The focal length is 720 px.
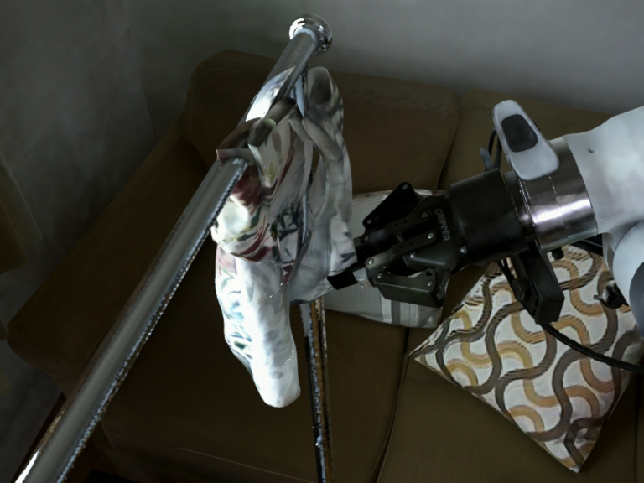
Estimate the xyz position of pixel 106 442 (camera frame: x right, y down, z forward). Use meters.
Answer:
(-0.526, 0.491, 1.759)

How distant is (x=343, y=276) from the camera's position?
2.113 feet

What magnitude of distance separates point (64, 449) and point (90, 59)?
1.919 m

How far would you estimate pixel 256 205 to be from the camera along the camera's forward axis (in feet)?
1.665

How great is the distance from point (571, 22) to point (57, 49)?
4.431 ft

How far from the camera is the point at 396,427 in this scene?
5.343ft

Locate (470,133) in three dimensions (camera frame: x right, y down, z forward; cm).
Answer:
(36.3, -26.4, 176.3)

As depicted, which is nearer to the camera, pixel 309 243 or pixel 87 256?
pixel 309 243

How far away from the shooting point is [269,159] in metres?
0.475

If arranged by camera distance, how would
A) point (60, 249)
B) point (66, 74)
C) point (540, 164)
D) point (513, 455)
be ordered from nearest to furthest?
point (540, 164) → point (513, 455) → point (66, 74) → point (60, 249)

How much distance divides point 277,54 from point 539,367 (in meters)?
1.209

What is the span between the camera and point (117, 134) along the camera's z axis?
91.01 inches

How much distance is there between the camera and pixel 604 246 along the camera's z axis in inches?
25.34

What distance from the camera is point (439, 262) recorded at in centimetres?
60.4

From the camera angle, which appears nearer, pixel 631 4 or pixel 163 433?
pixel 163 433

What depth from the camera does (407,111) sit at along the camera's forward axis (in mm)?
1775

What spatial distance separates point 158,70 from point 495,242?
1.964 m

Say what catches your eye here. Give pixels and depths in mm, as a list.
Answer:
- white patterned garment (274, 210): 534 mm
- clothes rack (200, 220): 429 mm
